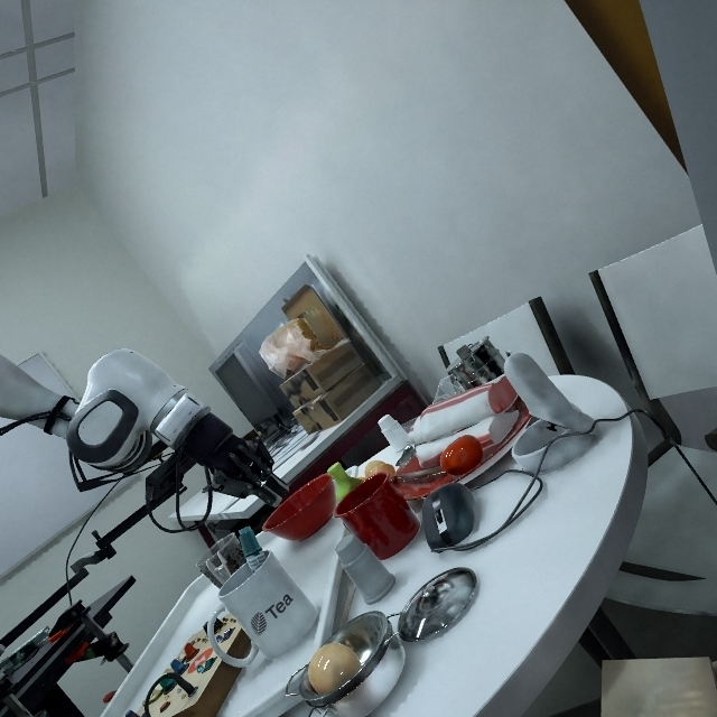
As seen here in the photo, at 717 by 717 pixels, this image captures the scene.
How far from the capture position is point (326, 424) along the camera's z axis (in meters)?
2.161

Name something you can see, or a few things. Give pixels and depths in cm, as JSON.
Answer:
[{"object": "grey shaker", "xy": [360, 573], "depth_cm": 65.0}, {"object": "clear measuring jug", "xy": [221, 571], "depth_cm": 97.2}, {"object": "metal container", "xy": [374, 633], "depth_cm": 55.2}, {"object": "steel lid", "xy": [430, 606], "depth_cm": 54.7}, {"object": "white mug", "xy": [277, 621], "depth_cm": 67.9}, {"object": "red mug", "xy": [392, 517], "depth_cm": 72.9}]

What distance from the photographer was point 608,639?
3.737 ft

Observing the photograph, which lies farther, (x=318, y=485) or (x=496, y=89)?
(x=496, y=89)

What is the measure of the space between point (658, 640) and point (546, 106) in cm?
121.6

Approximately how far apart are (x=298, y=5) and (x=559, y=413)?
1429 mm

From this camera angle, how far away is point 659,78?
1.191 ft

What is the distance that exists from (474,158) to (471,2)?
341mm

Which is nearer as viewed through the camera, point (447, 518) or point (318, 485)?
point (447, 518)

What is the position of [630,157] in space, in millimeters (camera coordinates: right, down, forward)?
(556, -411, 1188)

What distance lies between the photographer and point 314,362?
2057 millimetres

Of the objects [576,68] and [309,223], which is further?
[309,223]

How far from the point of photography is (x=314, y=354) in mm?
2027

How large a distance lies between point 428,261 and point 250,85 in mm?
836

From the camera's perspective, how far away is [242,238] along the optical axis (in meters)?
2.543

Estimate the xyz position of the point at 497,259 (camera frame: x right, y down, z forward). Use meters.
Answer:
(0.382, -0.272, 1.590)

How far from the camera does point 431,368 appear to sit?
6.891ft

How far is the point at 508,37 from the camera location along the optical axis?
4.015ft
